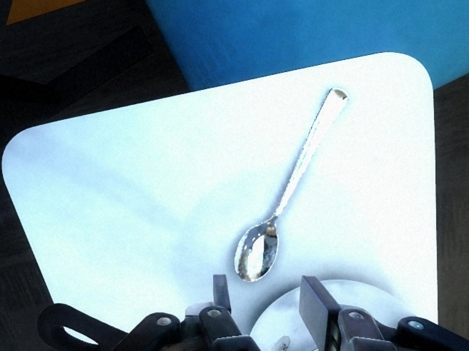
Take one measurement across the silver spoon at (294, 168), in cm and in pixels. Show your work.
True size ≈ 17.1 cm
Endpoints: (243, 280), (331, 88)
Apparent size = sqrt((331 - 243)^2 + (280 - 88)^2) = 211 px
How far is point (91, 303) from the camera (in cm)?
31.6
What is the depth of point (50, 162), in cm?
27.6
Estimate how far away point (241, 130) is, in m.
0.26
